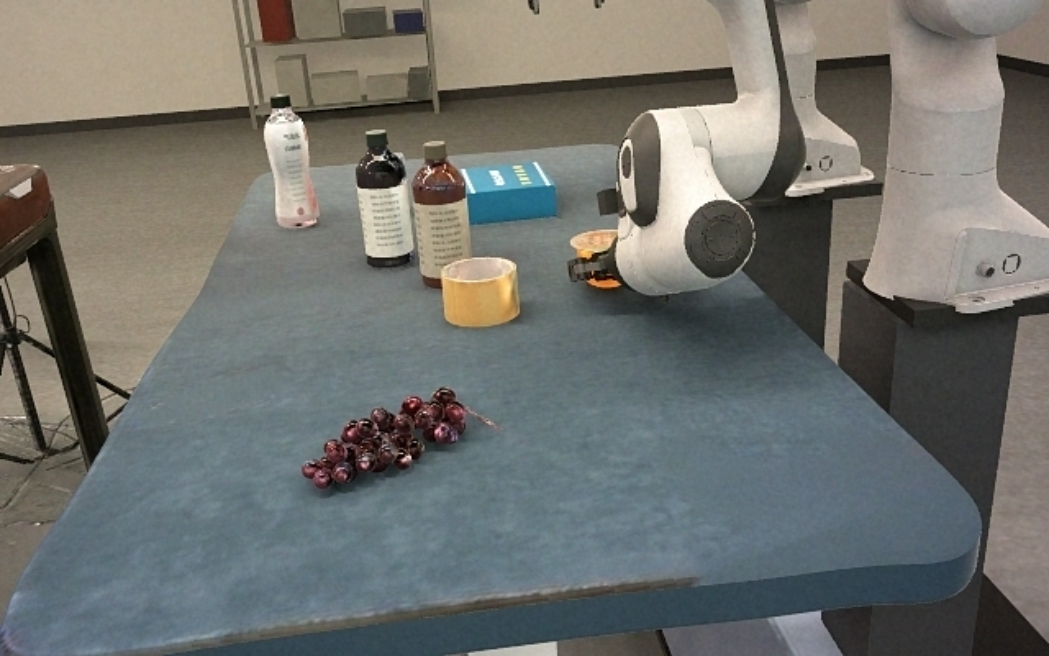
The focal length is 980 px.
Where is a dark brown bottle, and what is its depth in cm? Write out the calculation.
Position in the image: (376, 195)
Edges: (378, 147), (391, 266)
Size in the image = sqrt((391 - 378)^2 + (266 - 147)^2) = 120 px
Physical size: about 15.9 cm
Distance from the camera = focal length * physical size / size in the image = 980 * 15.9 / 120 = 129.8 cm
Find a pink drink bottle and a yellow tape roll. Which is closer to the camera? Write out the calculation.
Pink drink bottle: at (289, 138), depth: about 149.1 cm
Yellow tape roll: at (464, 292), depth: about 110.9 cm
Depths: 110.9 < 149.1
Closer to the camera: yellow tape roll
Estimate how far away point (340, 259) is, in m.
1.387
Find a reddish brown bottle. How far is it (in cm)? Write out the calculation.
Position in the image: (440, 202)
Edges: (416, 225), (468, 220)
Size in the image = sqrt((468 - 416)^2 + (225 - 220)^2) = 52 px
Physical size: about 6.5 cm
Distance from the camera = focal length * physical size / size in the image = 980 * 6.5 / 52 = 122.5 cm
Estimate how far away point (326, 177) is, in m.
1.860
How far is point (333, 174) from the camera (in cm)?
188.2
